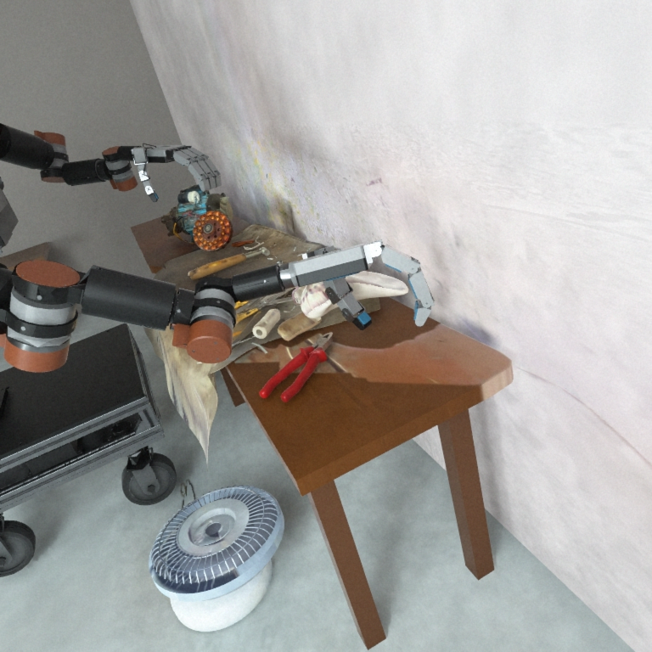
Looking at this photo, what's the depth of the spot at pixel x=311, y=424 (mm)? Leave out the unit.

774

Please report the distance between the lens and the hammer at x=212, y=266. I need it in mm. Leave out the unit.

1474

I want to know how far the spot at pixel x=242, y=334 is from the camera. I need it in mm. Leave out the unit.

1075

